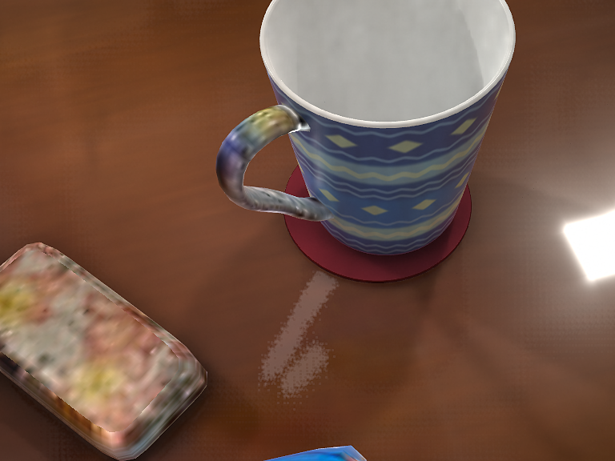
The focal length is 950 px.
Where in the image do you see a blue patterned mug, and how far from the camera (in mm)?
[351,104], 438 mm

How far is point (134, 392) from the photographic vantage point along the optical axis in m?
0.375

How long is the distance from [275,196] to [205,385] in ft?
0.277

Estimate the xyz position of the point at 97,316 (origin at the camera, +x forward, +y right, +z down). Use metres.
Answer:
(0.395, -0.087, 0.036)

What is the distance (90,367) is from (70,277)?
0.045 metres

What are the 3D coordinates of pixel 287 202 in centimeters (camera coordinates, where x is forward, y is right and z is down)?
(37.8, -0.8, -1.1)

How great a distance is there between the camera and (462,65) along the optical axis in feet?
1.321

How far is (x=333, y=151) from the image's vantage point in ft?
1.163

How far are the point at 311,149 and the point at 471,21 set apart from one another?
8.6 centimetres

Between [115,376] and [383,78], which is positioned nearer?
[115,376]

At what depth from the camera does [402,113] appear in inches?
17.47

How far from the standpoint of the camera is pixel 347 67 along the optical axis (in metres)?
0.422

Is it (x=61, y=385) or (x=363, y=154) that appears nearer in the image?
(x=363, y=154)

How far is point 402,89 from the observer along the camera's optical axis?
1.423 feet

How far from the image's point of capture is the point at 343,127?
1.102 feet

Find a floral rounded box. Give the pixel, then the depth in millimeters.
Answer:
(95, 388), 377 millimeters

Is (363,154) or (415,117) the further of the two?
(415,117)

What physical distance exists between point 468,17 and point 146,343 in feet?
0.610

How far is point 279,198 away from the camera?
373 mm
